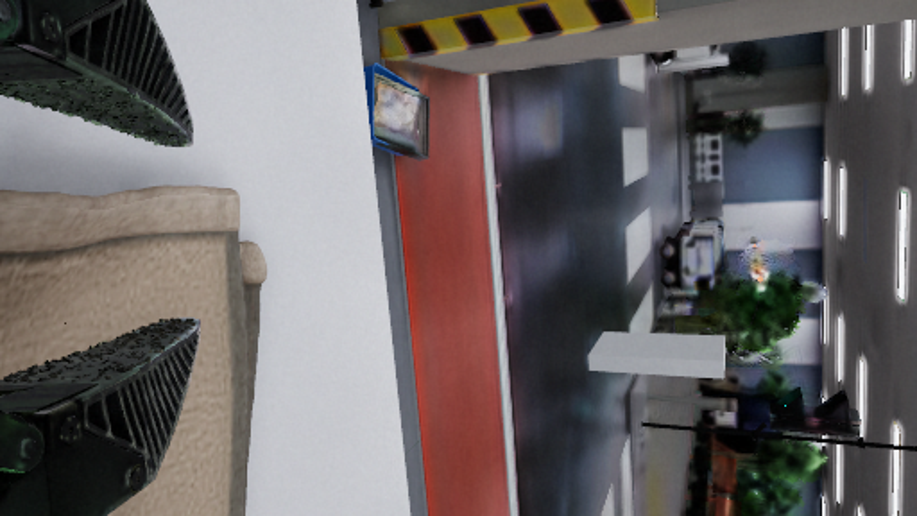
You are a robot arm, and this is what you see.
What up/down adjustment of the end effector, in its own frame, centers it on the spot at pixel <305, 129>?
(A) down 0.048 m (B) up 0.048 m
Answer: (B)
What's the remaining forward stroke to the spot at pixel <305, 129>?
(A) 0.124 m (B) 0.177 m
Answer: (A)
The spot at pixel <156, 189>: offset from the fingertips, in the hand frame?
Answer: Left 0.017 m, up 0.014 m, forward 0.016 m
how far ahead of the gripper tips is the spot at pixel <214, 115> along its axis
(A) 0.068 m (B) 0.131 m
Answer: (A)
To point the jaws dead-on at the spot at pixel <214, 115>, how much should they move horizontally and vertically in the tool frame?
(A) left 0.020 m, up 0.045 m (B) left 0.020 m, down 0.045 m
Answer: (A)
